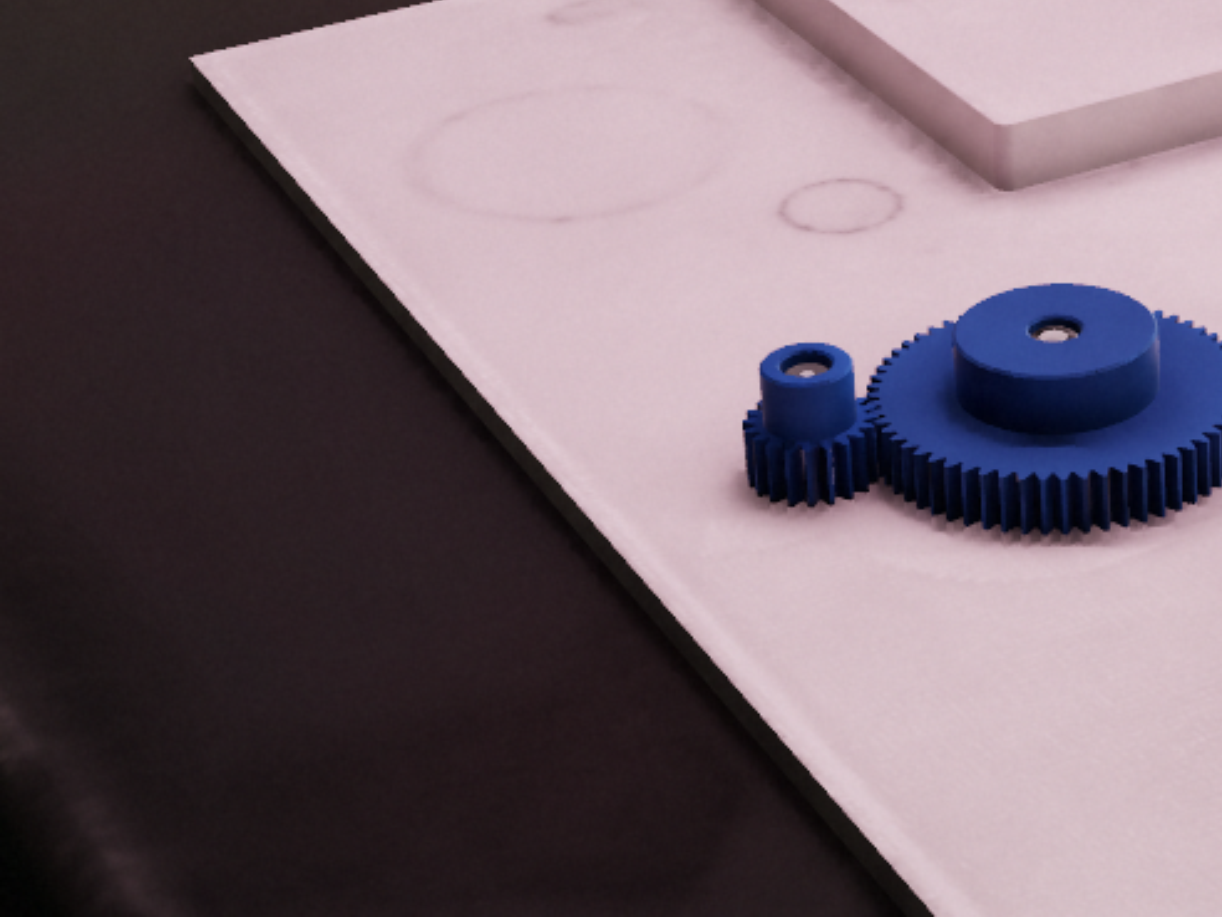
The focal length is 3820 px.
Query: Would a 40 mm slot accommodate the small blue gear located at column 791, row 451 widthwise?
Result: Yes.
